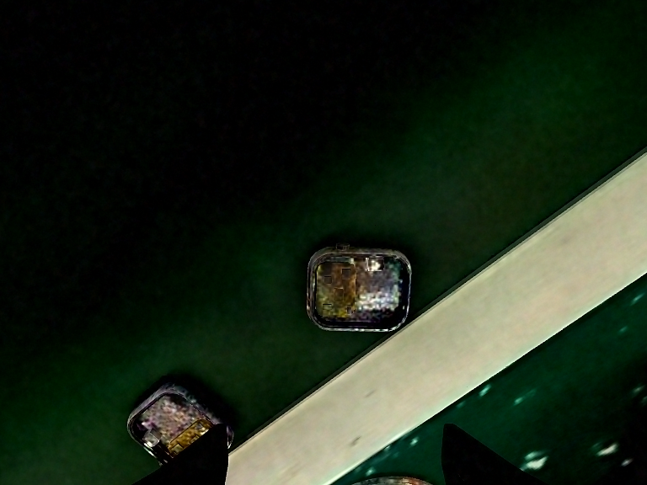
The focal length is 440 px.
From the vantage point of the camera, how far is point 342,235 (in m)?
0.198

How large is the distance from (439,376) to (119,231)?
0.165m

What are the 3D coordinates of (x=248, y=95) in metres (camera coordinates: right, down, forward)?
(-0.031, -0.061, 0.182)

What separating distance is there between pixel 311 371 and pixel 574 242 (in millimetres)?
136

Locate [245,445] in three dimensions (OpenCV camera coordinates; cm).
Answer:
(-4.0, 10.3, 22.2)

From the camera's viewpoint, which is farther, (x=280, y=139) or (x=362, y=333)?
(x=362, y=333)

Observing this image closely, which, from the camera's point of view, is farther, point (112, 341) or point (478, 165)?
point (112, 341)

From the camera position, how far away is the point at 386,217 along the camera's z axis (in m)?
0.196

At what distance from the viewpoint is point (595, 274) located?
199 mm

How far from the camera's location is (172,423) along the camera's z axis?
0.217m

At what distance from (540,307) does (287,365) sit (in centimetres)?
12.3

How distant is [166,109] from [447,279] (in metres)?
0.145

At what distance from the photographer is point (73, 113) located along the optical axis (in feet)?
0.600

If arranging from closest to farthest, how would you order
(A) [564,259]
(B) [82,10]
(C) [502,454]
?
(B) [82,10], (A) [564,259], (C) [502,454]

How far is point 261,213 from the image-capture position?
0.640 feet

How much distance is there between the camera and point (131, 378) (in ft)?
0.712

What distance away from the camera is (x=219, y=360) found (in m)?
0.215
